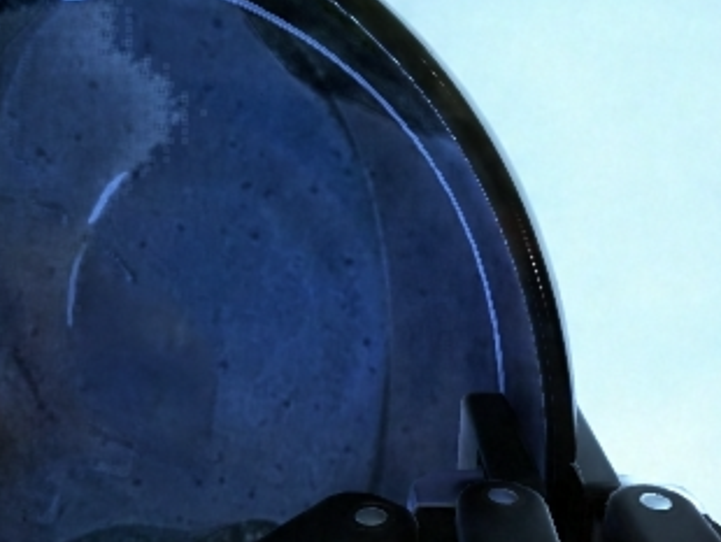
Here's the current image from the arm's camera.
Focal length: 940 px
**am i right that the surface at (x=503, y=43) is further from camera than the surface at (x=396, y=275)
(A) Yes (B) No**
(A)

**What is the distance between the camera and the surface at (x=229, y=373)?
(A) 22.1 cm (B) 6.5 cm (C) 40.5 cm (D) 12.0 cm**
(A)

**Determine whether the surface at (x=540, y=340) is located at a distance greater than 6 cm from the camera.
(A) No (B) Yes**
(B)

